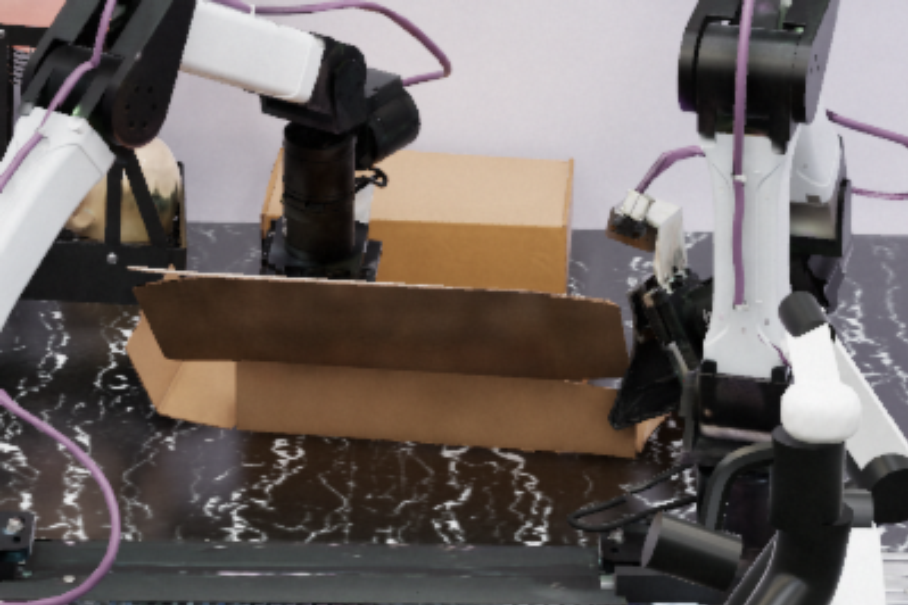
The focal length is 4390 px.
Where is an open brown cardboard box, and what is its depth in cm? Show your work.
Location: (228, 330)
Edge pixels: (127, 342), (623, 377)
Apparent size = sqrt((623 - 127)^2 + (377 - 342)^2) = 497 px
Real size ≈ 40.1 cm
Depth = focal length * real size / apparent size = 4390 * 40.1 / 497 = 354.2 cm
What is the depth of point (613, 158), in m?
3.938
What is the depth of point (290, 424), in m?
3.432
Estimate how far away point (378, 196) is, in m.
3.772
